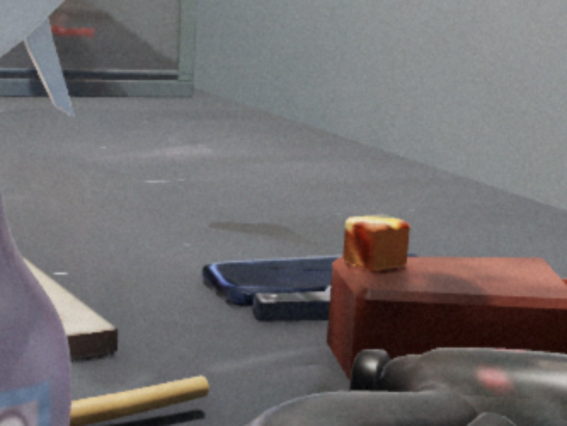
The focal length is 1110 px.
I need to know which is nearer the camera, the point at x=278, y=290 or the small thin paintbrush @ x=126, y=408. Tell me briefly.
The small thin paintbrush @ x=126, y=408.

I need to know which is nearer the camera, the point at x=399, y=290 or the point at x=314, y=264. Tell me briefly.
The point at x=399, y=290.

I need to know which is nearer the camera, the point at x=421, y=413 or the point at x=446, y=305. Tell me briefly.
The point at x=421, y=413.

Say how far the small thin paintbrush @ x=126, y=408 is from the point at x=314, y=264. Tell me briefly.
Estimated: 10.2 inches.

Find the distance between the point at x=194, y=396 and the camera. Tell me briefly.
About 19.2 inches from the camera.

